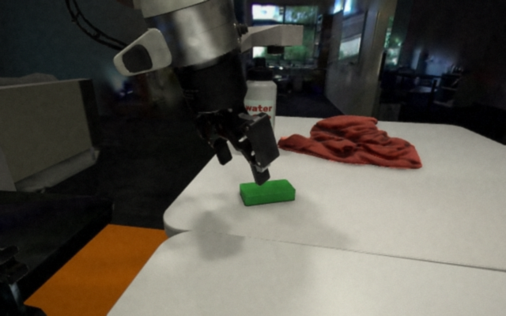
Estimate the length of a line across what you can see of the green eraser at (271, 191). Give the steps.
Physical size ~ 10.7 cm
Edges: (240, 195), (294, 189)
Size in pixels = sqrt((294 - 240)**2 + (195 - 189)**2) = 54 px
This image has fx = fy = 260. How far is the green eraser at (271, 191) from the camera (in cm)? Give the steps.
Depth = focal length * physical size / size in pixels = 260 * 10.7 / 54 = 51.5 cm
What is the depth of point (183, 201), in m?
0.50
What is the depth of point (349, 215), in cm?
46.5
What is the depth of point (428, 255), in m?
0.37
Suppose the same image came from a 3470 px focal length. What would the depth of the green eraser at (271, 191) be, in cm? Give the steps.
Depth = focal length * physical size / size in pixels = 3470 * 10.7 / 54 = 687.6 cm
